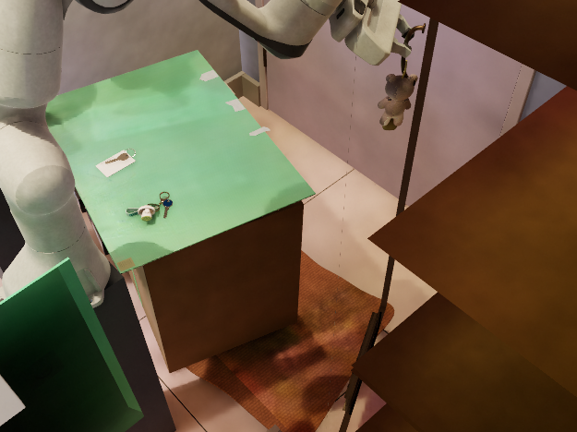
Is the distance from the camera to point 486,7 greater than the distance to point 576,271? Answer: Nope
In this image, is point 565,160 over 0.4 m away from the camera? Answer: Yep
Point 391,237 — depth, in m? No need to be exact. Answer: 0.92
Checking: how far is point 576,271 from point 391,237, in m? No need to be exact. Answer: 0.23
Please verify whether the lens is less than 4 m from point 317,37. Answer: Yep
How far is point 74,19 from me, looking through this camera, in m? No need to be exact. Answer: 2.07
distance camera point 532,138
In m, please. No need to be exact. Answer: 1.04
